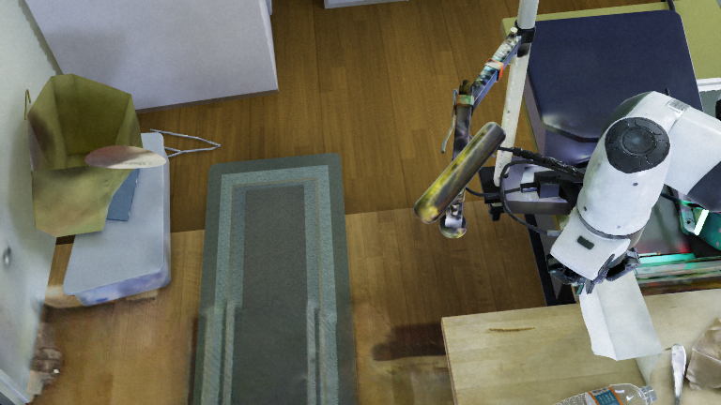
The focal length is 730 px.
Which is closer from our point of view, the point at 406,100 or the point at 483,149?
the point at 483,149

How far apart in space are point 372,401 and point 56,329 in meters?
1.066

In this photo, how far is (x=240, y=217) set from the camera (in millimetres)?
2612

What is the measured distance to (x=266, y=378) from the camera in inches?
88.19

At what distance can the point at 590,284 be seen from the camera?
107.1 centimetres

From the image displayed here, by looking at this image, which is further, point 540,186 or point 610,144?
point 540,186

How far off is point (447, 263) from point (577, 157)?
100.1cm

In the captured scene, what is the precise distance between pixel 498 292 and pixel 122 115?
4.528ft

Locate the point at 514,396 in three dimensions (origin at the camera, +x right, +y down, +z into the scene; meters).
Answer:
(0.258, 0.324, 1.219)

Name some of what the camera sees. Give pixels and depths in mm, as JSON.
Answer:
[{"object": "bag", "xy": [107, 124], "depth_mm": 2515}, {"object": "metal spoon", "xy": [677, 369], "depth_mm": 1220}, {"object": "white paper sheet", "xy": [616, 314], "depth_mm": 1143}, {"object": "storage box", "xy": [127, 250], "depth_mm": 2402}]

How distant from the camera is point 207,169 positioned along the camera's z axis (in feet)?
9.069

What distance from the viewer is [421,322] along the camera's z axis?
2.329 meters

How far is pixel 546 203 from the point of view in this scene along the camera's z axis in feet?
4.920

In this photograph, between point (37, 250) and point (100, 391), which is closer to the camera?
point (100, 391)

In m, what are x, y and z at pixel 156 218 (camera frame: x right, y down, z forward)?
(-0.692, 0.056, 2.474)

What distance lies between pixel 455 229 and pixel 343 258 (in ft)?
4.924

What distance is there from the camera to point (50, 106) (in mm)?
2428

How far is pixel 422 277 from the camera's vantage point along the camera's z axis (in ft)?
7.959
